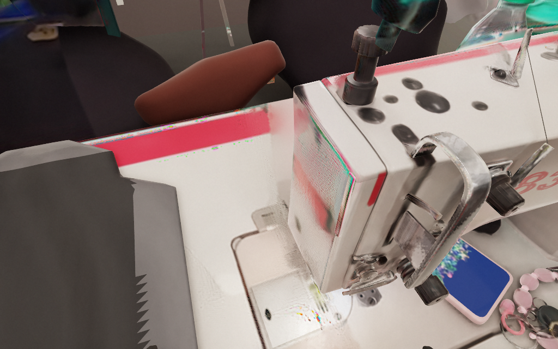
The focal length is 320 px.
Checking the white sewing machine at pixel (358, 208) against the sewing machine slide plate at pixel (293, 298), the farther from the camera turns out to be the sewing machine slide plate.
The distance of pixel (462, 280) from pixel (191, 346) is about 272 millimeters.
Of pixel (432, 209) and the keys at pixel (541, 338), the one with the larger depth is the keys at pixel (541, 338).
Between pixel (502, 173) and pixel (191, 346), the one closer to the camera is pixel (502, 173).
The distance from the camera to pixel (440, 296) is 195 millimeters.
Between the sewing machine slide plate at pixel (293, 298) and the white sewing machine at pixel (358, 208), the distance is 200 millimeters.
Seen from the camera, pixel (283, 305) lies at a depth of 315 millimeters.
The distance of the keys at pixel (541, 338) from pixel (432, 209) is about 266 millimeters.
